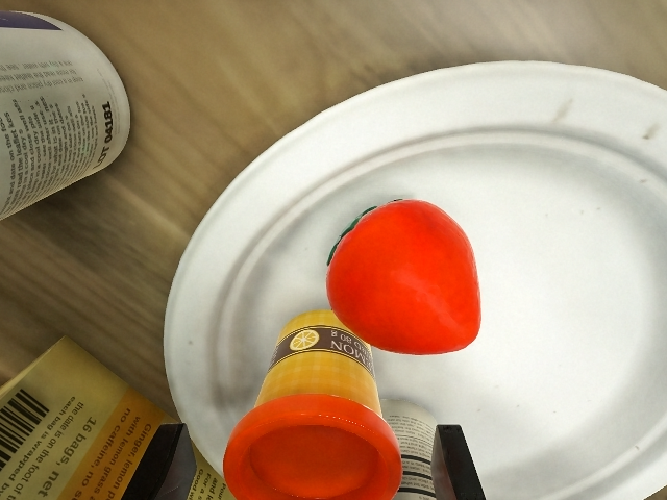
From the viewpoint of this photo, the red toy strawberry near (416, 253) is 103 mm away.
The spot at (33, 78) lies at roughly 90 mm from the camera.
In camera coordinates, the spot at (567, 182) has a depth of 131 mm.
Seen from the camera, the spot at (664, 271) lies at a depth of 143 mm.
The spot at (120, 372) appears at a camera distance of 177 mm.
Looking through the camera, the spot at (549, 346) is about 162 mm away.
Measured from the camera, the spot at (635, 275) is 146 mm away.
